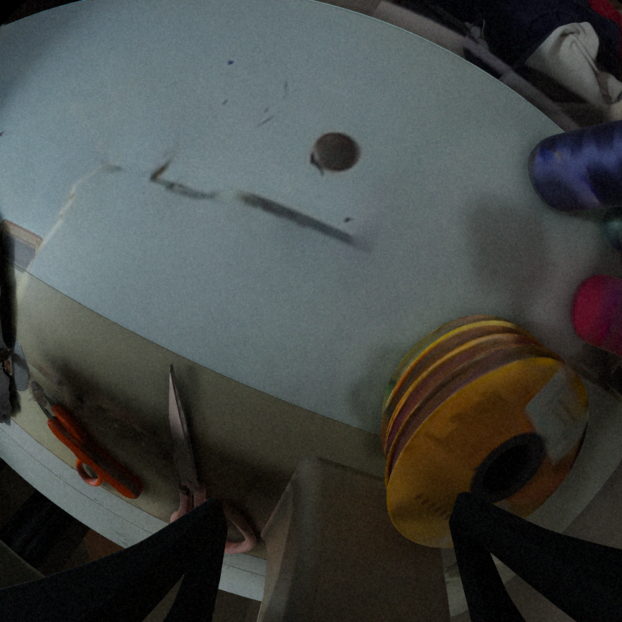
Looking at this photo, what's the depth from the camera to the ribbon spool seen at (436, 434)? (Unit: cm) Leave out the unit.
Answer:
10.8
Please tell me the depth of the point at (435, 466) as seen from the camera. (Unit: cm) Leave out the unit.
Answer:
11.1
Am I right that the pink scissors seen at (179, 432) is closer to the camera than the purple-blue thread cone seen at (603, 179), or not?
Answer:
no
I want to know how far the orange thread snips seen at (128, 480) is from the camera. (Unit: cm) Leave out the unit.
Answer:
19.1
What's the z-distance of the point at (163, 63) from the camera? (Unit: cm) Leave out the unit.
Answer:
13.5
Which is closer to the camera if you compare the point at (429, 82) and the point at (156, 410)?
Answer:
point at (429, 82)
